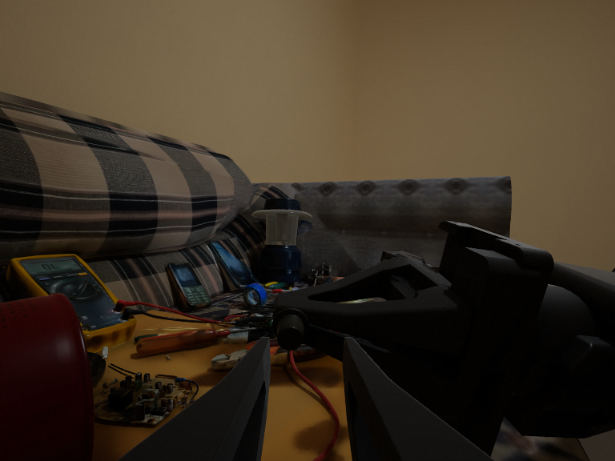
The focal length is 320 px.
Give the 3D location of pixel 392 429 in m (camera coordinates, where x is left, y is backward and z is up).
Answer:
(-0.016, -0.062, -0.038)

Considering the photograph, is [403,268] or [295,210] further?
[295,210]

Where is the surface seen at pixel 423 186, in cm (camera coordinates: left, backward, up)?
(-28.9, -80.5, 11.1)

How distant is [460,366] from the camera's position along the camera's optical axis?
0.129 m

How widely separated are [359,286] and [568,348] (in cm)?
9.4

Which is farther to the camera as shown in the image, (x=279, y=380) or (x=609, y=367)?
(x=279, y=380)

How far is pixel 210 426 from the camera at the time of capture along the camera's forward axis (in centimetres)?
6.3

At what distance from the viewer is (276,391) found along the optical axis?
30.6cm

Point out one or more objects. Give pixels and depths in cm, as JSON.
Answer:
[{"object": "feature phone", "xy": [184, 286], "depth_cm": 61.3}, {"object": "black smartphone", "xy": [240, 272], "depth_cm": 76.7}, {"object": "brown circuit board", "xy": [111, 402], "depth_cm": 27.0}, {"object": "orange-red handled screwdriver", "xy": [163, 340], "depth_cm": 38.2}]

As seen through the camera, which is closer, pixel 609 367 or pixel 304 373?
pixel 609 367

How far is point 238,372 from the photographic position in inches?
3.39

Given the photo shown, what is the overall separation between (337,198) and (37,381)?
772 mm

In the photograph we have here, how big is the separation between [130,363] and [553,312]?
39.1 cm

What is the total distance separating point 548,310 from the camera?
0.480ft

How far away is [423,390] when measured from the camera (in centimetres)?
13.1

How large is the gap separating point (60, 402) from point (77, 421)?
13mm

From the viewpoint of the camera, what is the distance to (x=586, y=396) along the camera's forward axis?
0.453 feet

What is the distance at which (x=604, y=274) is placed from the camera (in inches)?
6.94
